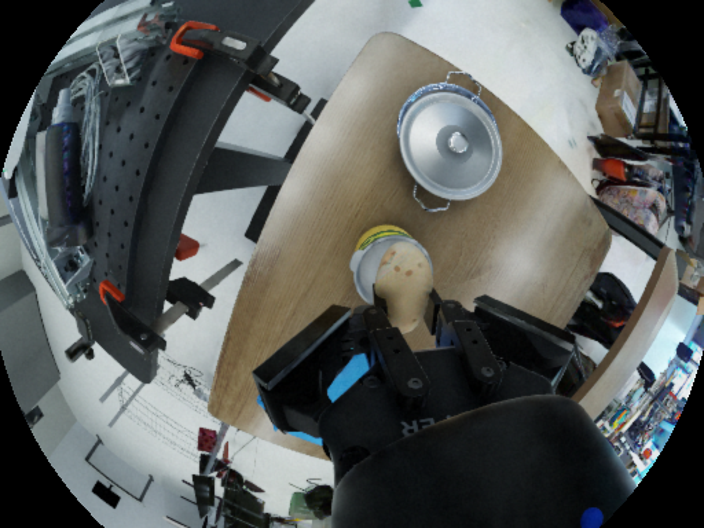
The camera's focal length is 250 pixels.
For this image, determine the depth of the beige potato at (407, 305).

13.9 centimeters

Find the distance between the silver pot lid at (461, 142) and the camera.

17.4 centimeters

hey which is further back, point (487, 311) or the dark cylinder at (76, 223)

the dark cylinder at (76, 223)

Camera-wise, point (195, 310) or point (212, 43), which is closer?

point (212, 43)

Tell me the distance between the camera and point (156, 315).

20.8 centimeters

Estimate the true distance between point (195, 310) and point (531, 367).

31.4 centimeters

Is distance camera to point (378, 91) smaller than 40 centimeters? Answer yes or no.

yes

Please tell me whether point (167, 62) or point (531, 367) is farther from the camera.

point (167, 62)

